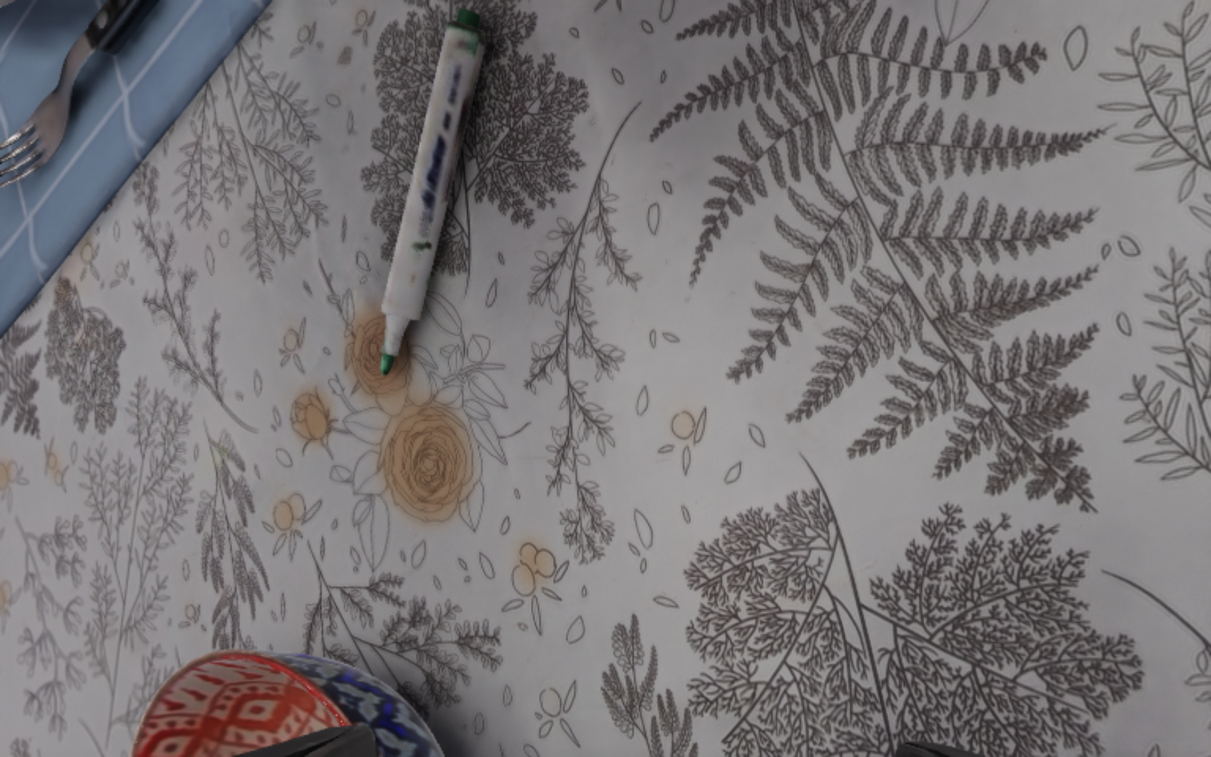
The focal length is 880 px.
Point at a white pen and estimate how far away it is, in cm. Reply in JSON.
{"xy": [459, 92], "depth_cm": 27.4}
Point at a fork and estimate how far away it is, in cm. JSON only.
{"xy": [122, 21], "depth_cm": 35.5}
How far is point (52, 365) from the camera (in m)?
0.398
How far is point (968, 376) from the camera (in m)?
0.208
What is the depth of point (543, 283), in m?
0.267
